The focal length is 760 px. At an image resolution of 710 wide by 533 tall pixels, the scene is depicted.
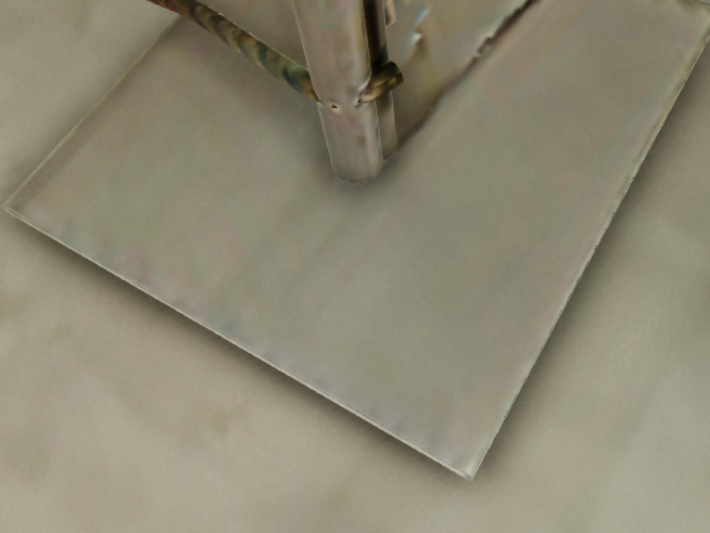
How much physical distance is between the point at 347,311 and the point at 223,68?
0.087 m

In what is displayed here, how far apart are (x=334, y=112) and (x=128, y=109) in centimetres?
7.8

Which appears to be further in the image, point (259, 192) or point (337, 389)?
point (259, 192)

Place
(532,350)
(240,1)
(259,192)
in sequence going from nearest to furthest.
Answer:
(532,350), (259,192), (240,1)

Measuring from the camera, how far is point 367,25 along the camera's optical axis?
0.159m

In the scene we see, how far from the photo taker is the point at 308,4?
0.473 feet

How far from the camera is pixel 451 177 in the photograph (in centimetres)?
20.1

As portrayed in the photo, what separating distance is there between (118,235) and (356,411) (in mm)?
80

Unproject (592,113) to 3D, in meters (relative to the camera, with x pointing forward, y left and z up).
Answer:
(0.205, -0.064, 0.041)

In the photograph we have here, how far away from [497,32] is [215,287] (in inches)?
4.28

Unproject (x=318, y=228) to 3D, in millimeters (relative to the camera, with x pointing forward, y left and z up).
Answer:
(198, 9, 10)

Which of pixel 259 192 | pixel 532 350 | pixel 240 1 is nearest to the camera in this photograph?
pixel 532 350

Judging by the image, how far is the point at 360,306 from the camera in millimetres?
187

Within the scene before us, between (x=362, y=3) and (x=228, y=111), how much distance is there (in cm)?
7.6

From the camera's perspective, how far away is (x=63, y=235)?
0.205 meters

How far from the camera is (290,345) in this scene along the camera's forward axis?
18.5 cm

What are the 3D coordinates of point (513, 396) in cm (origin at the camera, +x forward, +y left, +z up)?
(17.4, -3.6, -3.0)

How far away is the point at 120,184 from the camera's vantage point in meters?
0.211

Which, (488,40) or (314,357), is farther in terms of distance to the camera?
(488,40)

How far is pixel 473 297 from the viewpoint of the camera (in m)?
0.185

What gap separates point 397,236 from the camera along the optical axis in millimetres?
195

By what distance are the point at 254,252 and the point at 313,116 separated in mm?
44
